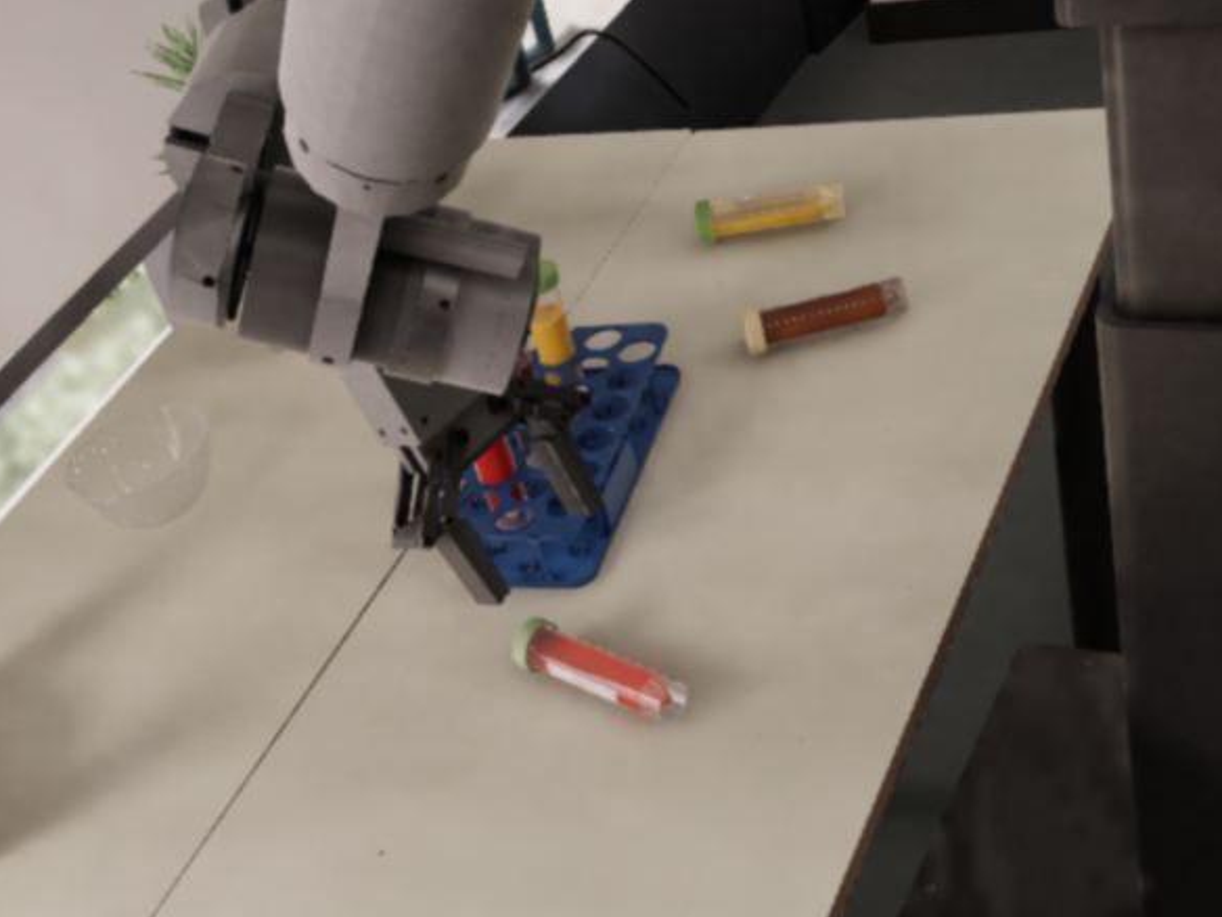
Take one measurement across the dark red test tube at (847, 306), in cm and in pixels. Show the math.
Actual size ~ 10.5 cm
Edges: (762, 328), (905, 293)
Size in pixels = sqrt((905 - 762)**2 + (328 - 293)**2) = 147 px
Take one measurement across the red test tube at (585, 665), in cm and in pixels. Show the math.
Actual size ~ 10.7 cm
Edges: (531, 642), (683, 707)
Size in pixels = sqrt((683 - 531)**2 + (707 - 642)**2) = 165 px
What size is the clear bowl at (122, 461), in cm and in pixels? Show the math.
Actual size ~ 11.3 cm
Edges: (79, 502), (208, 437)
Size in pixels = sqrt((208 - 79)**2 + (502 - 437)**2) = 144 px
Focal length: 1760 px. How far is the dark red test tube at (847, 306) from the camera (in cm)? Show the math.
Distance = focal length * actual size / size in pixels = 1760 * 10.5 / 147 = 125.7 cm
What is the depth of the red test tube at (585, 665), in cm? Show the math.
Distance = focal length * actual size / size in pixels = 1760 * 10.7 / 165 = 114.1 cm
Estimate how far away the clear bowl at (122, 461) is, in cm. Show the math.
Distance = focal length * actual size / size in pixels = 1760 * 11.3 / 144 = 138.1 cm
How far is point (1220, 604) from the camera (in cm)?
94.4
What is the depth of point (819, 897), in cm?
93.4
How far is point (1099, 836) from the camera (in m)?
1.344
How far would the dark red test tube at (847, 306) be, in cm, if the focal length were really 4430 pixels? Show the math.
Distance = focal length * actual size / size in pixels = 4430 * 10.5 / 147 = 316.4 cm
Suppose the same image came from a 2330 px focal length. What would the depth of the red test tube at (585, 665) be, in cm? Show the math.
Distance = focal length * actual size / size in pixels = 2330 * 10.7 / 165 = 151.1 cm
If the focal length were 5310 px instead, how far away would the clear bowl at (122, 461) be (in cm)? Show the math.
Distance = focal length * actual size / size in pixels = 5310 * 11.3 / 144 = 416.7 cm
